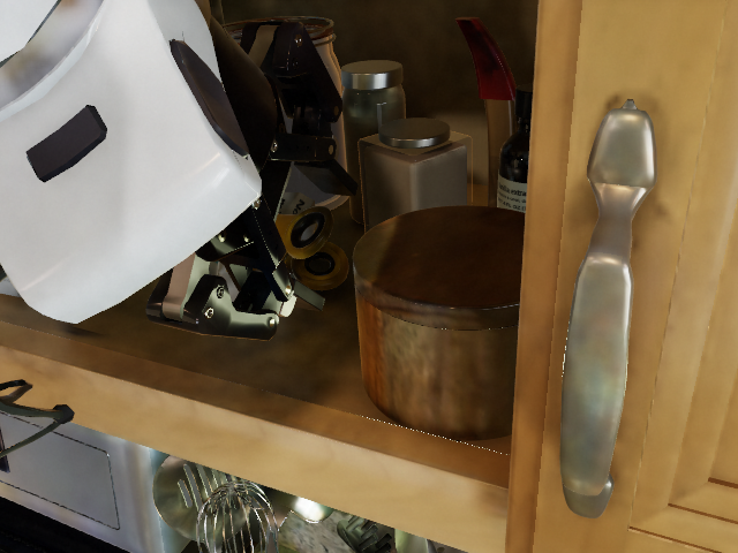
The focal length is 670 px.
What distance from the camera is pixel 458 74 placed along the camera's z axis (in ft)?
1.613

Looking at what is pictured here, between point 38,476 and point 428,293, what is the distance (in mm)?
655

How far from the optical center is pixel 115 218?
15.8 centimetres

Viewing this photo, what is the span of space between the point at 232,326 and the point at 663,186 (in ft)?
0.607

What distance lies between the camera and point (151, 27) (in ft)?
0.525

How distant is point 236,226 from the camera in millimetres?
278

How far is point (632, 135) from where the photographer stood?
14.5 cm

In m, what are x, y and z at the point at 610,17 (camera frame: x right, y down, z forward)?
(0.050, -0.054, 0.140)

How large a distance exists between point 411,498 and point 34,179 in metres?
0.186

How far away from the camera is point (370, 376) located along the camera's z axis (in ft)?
0.961

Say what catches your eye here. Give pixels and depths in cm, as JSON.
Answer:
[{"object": "slotted steel spoon", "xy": [171, 512], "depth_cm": 61.9}, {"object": "silver wire whisk", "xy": [228, 484], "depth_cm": 60.7}]

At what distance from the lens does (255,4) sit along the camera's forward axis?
53.6cm

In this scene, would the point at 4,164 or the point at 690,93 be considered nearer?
the point at 690,93

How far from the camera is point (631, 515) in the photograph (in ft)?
0.655

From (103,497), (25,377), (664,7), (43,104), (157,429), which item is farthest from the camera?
(103,497)

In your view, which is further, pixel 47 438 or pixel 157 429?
pixel 47 438

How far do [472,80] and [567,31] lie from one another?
14.01 inches

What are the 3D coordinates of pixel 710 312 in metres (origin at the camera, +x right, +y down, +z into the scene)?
(0.084, 0.009, 0.164)
